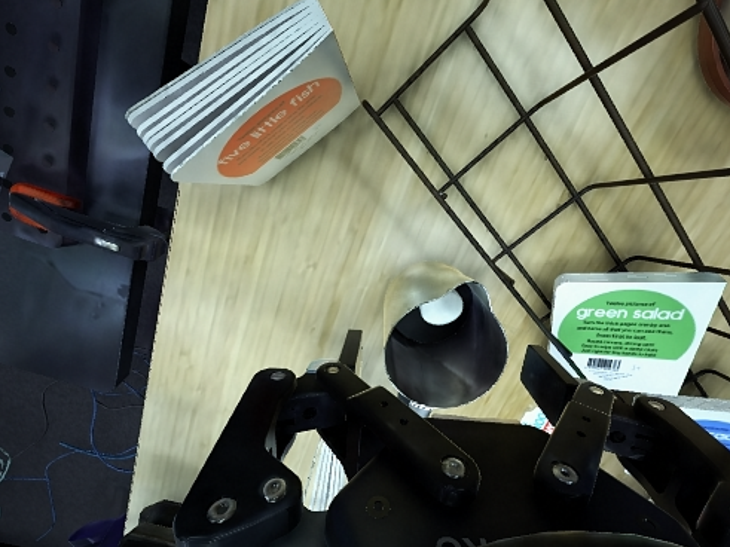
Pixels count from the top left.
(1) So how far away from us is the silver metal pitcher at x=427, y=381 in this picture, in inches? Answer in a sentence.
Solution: It's roughly 7.8 inches from the lens.
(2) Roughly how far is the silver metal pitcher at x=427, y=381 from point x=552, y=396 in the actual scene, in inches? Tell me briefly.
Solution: roughly 3.5 inches
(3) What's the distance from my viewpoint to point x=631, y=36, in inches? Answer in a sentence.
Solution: That's 7.5 inches.
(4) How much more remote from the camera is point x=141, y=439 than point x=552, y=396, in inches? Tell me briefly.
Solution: Around 7.3 inches, I think.
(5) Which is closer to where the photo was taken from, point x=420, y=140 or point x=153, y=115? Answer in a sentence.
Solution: The closer one is point x=153, y=115.
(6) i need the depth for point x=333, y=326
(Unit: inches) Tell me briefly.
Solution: Roughly 10.2 inches from the viewpoint.
